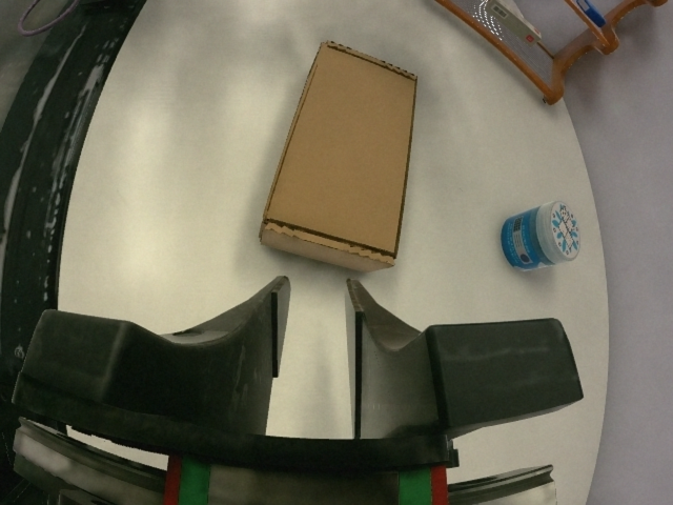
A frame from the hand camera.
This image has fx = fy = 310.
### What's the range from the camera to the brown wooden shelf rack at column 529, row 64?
38.9 cm

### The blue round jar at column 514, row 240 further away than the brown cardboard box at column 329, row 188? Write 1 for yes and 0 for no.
1

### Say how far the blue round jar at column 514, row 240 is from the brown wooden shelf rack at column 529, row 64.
34.2 cm

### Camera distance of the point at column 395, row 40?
33.1 cm

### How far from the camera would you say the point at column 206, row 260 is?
22.6 cm

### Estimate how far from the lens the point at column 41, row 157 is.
18.9 cm

